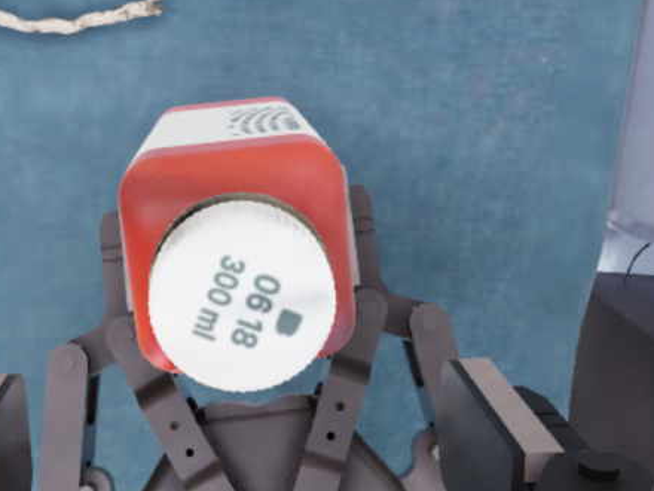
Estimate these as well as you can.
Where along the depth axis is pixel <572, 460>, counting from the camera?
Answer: 4 inches.
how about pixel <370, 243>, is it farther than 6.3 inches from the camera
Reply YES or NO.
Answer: YES.
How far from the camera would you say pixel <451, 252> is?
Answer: 17 inches.
